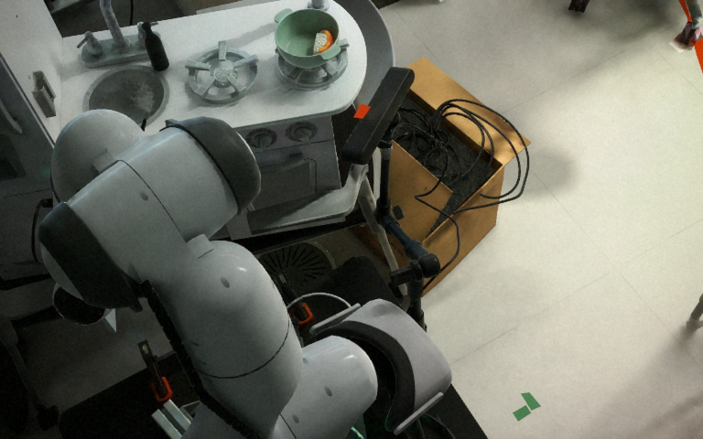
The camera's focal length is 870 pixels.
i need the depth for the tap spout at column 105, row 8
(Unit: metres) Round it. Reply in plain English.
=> I'd say 1.6 m.
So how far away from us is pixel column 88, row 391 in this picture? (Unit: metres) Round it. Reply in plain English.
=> It's 2.3 m away.
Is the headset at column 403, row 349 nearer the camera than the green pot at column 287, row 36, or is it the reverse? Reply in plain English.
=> That would be the headset.
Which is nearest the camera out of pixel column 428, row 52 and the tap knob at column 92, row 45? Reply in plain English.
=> The tap knob at column 92, row 45 is closest.
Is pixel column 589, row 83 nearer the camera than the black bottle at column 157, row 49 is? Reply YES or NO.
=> NO
